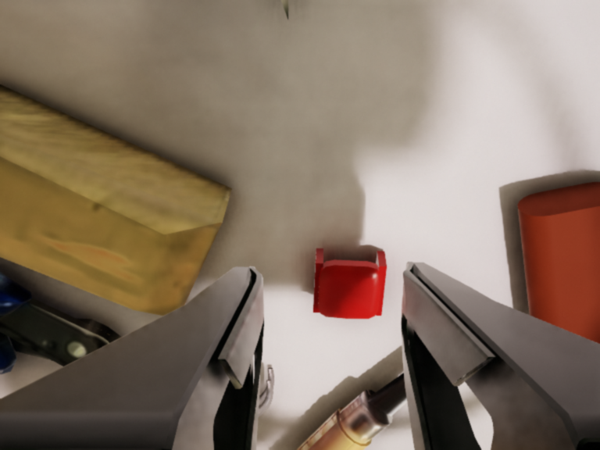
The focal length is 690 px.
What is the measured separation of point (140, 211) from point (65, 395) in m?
0.071

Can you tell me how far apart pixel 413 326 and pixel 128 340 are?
2.09 inches

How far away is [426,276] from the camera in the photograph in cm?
12.5

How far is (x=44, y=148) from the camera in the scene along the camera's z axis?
0.138 metres

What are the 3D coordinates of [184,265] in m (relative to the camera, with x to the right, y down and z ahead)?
(-0.025, 0.009, 0.148)

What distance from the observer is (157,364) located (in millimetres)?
81

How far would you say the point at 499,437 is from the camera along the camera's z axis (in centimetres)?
8.6

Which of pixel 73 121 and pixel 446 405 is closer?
pixel 446 405

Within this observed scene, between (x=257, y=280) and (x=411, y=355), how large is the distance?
3.6 centimetres

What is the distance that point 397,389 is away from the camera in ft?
0.588

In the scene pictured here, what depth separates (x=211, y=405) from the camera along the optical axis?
0.282 feet

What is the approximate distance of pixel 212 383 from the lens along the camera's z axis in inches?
3.39

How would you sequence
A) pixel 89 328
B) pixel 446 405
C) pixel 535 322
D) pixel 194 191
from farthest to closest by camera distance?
pixel 89 328, pixel 194 191, pixel 446 405, pixel 535 322

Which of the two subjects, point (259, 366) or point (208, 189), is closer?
point (259, 366)

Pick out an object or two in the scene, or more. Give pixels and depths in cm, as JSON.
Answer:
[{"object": "red block", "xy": [353, 292], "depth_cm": 16.3}, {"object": "grey curved tweezers", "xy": [264, 397], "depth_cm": 18.9}]

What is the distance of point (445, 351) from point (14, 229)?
9.0cm

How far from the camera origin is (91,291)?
0.480ft

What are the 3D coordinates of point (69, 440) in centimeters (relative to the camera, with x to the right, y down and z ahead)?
(-2.2, 2.0, 6.5)
